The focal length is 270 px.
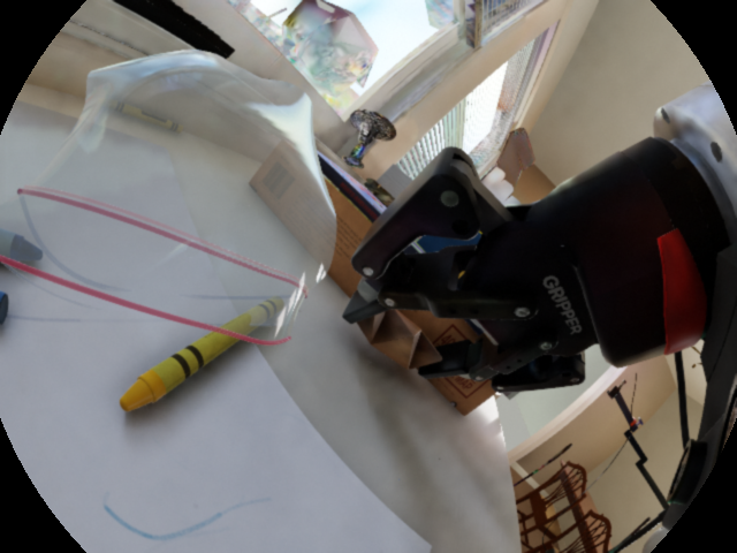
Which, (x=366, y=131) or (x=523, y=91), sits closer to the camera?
(x=366, y=131)

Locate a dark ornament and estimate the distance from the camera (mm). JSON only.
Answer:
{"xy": [366, 138], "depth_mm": 439}

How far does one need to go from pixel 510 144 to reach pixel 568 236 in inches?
10.39

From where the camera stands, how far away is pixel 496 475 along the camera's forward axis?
153mm

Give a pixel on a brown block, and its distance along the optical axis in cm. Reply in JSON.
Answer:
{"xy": [400, 328], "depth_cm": 15.8}

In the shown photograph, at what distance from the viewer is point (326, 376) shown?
12.2 centimetres

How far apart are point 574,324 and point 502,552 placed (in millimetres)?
138

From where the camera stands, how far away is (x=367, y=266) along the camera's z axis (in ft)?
0.354

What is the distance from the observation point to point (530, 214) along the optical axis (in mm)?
80

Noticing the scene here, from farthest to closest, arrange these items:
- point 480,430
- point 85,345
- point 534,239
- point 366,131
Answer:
point 366,131, point 480,430, point 534,239, point 85,345

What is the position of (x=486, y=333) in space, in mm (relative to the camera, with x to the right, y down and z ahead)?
(55, 26, 116)

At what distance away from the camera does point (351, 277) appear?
20.9 centimetres

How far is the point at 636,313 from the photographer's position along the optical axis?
1.86 inches

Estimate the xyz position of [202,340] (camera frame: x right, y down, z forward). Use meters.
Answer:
(-0.053, 0.020, 0.073)

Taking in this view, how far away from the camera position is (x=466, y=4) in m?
0.295

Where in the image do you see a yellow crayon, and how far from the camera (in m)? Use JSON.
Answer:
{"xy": [220, 342], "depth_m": 0.079}

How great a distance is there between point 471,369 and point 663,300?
11.5 cm

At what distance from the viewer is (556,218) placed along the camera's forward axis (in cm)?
6.8

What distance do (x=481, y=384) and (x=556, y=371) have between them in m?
0.084

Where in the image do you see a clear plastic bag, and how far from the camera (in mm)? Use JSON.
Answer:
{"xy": [177, 203], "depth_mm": 54}

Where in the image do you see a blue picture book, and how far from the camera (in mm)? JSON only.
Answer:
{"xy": [359, 195], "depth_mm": 207}

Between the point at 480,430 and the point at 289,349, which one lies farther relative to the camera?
the point at 480,430
